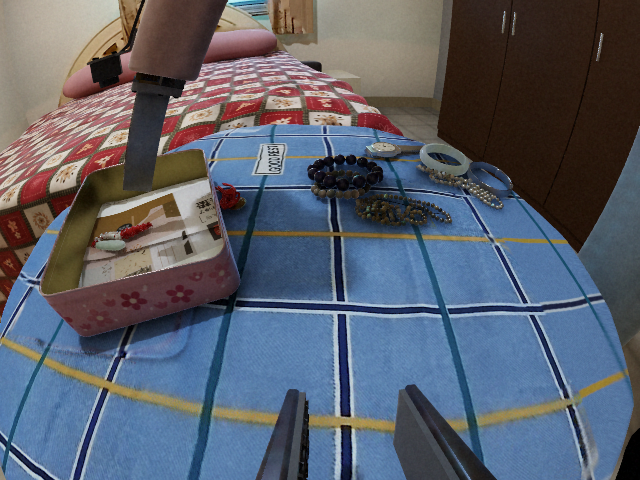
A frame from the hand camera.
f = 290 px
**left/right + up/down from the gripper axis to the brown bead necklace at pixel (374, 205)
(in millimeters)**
Move 42 mm right and 102 mm up.

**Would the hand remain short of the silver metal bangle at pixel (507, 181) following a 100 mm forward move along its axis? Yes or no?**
Yes

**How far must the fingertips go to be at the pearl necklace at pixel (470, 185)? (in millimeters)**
316 mm.

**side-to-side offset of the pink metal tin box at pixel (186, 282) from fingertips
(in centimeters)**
It comes to 10.1 cm left.

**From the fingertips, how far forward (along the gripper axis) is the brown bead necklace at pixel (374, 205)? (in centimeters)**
About 19.1 cm.

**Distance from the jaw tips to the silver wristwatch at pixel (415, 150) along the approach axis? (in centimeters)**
Looks like 29.7 cm.

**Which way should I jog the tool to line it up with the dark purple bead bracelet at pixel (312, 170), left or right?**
Left.

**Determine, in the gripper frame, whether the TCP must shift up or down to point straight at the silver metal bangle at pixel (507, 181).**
Move the gripper up.

